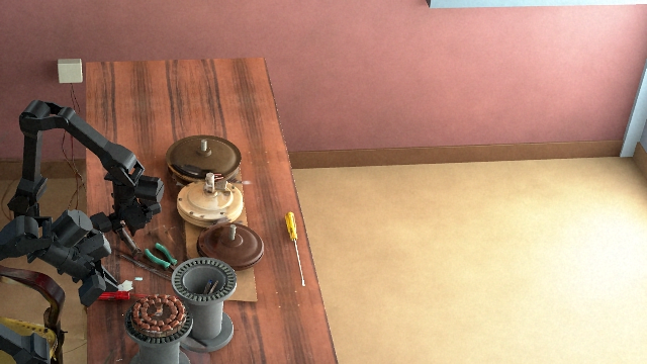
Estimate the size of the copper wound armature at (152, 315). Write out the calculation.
Actual size ≈ 12.6 cm
Edges: (130, 315), (185, 315)
Size in pixels = 185 − 130 = 55 px
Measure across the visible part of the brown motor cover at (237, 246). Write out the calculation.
Actual size ≈ 17.9 cm
Edges: (201, 233), (261, 256)
Size in pixels = √((261 − 201)² + (256 − 233)²) = 64 px
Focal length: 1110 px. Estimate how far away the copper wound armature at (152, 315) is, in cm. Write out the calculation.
Depth = focal length × actual size ÷ size in pixels = 1110 × 12.6 ÷ 55 = 254.3 cm
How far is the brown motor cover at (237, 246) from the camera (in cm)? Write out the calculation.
Depth = focal length × actual size ÷ size in pixels = 1110 × 17.9 ÷ 64 = 310.5 cm
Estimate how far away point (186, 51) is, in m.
4.179
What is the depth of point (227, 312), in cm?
284.4
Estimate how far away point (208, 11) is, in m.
4.090
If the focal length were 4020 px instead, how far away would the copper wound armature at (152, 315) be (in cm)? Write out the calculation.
Depth = focal length × actual size ÷ size in pixels = 4020 × 12.6 ÷ 55 = 920.9 cm
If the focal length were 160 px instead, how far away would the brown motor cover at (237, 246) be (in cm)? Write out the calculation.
Depth = focal length × actual size ÷ size in pixels = 160 × 17.9 ÷ 64 = 44.8 cm
